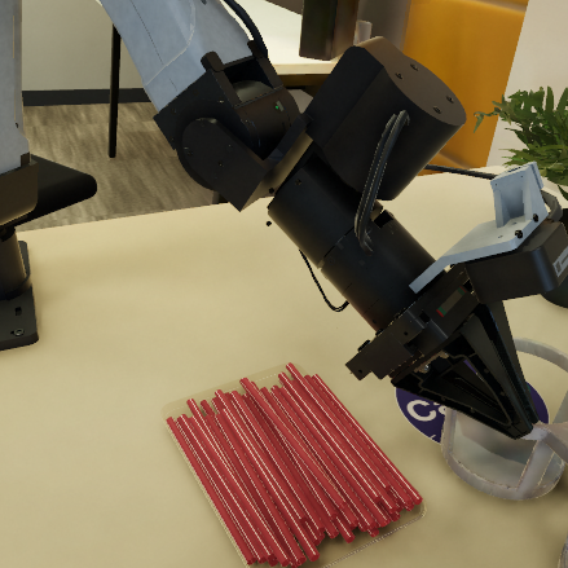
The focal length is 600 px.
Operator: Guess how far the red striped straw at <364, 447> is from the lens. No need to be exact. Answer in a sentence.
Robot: It's about 42 cm away.
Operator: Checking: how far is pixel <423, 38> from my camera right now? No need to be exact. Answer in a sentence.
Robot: The camera is 186 cm from pixel <423, 38>.
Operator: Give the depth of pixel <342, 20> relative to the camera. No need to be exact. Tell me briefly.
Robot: Depth: 158 cm.
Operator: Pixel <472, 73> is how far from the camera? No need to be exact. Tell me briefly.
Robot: 169 cm or so.
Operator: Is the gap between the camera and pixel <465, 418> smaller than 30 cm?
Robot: no
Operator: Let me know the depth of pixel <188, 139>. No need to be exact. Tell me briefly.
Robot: Approximately 36 cm.
